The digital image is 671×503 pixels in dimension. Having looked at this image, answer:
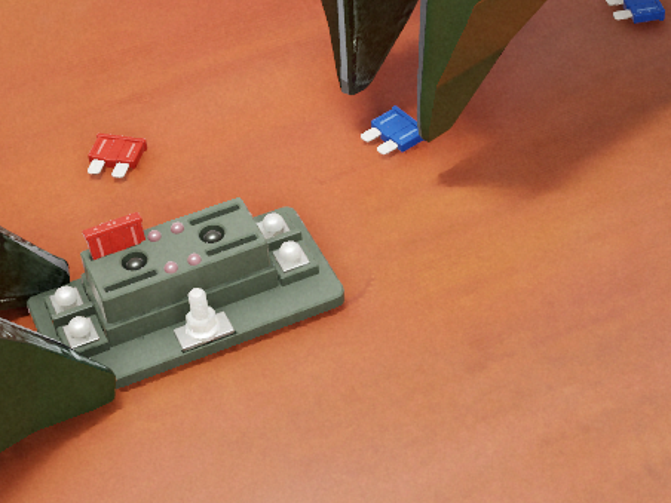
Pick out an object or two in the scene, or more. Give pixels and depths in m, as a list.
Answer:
- red fuse (120, 156): 0.589 m
- blue fuse (395, 120): 0.592 m

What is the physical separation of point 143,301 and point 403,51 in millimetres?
173

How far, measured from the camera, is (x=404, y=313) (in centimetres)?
53.0

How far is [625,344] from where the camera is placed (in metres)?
0.514

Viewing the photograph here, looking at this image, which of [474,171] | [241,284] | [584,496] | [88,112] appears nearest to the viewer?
[584,496]

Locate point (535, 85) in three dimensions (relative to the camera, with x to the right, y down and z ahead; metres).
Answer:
(0.077, -0.064, 0.608)

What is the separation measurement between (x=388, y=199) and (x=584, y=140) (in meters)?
0.078

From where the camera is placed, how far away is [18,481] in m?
0.492

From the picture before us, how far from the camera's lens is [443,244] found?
0.552 metres

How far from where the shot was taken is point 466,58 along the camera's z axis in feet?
1.757

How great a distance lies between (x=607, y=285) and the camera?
0.533 metres

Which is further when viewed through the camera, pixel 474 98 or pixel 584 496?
pixel 474 98

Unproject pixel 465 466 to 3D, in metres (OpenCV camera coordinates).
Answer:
(0.039, 0.065, 0.484)

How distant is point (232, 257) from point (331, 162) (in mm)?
82

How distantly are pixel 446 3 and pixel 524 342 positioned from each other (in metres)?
0.113

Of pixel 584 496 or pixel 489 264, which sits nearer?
pixel 584 496

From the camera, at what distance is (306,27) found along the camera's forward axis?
643mm

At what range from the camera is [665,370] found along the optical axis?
50.5 centimetres
